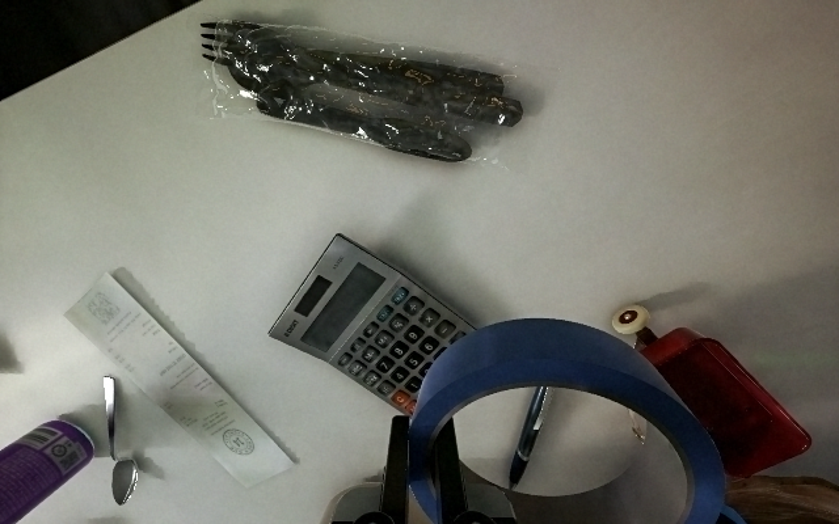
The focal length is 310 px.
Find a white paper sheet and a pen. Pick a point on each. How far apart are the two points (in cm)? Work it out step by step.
White paper sheet: at (109, 311), depth ≈ 27.6 cm
Pen: at (536, 409), depth ≈ 23.0 cm
Difference in the image plane ≈ 37.2 cm
Depth difference = 27.6 - 23.0 = 4.6 cm
Total distance = √(difference in the image plane² + depth difference²) = √(37.2² + 4.6²) = 37.5 cm
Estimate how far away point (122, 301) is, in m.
0.269
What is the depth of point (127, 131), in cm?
22.0
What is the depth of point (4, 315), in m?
0.302
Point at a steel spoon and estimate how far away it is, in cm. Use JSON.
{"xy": [122, 491], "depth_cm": 34.6}
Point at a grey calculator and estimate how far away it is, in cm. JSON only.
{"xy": [376, 309], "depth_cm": 21.8}
